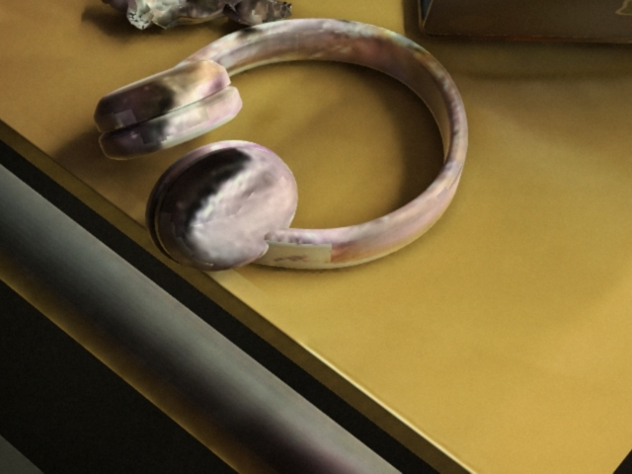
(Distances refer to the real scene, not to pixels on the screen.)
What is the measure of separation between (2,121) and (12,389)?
0.776 m

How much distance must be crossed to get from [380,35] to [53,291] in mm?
332

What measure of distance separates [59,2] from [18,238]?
1.137ft

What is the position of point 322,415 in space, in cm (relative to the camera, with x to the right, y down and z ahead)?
(0.2, 6.7, 41.1)

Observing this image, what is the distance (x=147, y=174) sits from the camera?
0.672 m

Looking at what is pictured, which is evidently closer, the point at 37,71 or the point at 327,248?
the point at 327,248

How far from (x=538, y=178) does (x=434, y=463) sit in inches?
7.60

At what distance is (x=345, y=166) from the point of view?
2.232 ft

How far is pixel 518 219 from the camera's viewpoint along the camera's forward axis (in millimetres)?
664

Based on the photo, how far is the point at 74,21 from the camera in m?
0.734

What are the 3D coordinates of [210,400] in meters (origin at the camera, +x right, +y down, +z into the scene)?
(-0.039, 0.061, 0.407)

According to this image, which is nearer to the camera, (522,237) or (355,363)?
(355,363)

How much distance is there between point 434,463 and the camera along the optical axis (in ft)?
1.979

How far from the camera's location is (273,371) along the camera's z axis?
1.419 meters

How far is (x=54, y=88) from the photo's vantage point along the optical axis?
704mm

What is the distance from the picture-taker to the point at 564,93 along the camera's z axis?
71.6cm

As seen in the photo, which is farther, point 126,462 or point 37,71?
point 126,462

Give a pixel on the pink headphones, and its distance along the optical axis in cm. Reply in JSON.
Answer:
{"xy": [247, 218], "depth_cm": 60.7}
